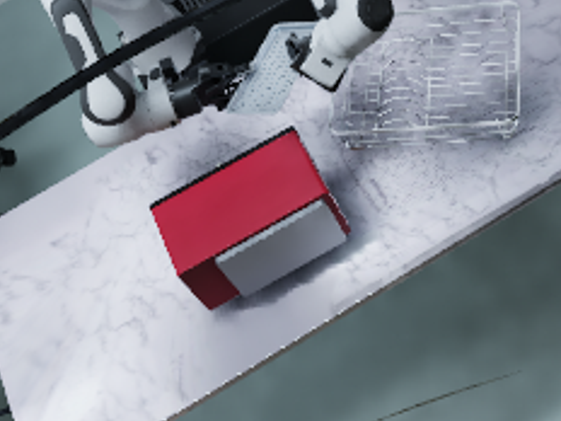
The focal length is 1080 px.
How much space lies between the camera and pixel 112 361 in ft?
7.313

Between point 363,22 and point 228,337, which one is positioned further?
point 228,337

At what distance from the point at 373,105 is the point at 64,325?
31.46 inches

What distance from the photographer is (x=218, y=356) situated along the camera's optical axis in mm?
2154

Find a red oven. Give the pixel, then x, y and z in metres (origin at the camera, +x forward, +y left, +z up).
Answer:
(226, 202), at (2.092, 0.103, 0.017)

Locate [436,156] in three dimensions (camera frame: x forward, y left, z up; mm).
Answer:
(2214, -323, 112)

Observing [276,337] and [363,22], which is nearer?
[363,22]

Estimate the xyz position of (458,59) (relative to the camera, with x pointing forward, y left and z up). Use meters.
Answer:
(2.315, -0.388, 0.329)

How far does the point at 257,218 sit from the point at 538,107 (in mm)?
633

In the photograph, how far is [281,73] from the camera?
2.081 meters

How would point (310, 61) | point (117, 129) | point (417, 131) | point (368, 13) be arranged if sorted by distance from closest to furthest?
point (368, 13), point (310, 61), point (117, 129), point (417, 131)

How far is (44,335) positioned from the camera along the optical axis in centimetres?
231.5

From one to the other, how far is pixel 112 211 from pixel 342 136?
0.536 meters

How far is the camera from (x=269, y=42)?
2.164 meters

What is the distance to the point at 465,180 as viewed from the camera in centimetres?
216.3

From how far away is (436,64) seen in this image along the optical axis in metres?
2.328

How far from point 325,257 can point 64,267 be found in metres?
0.591

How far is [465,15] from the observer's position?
2.367 meters
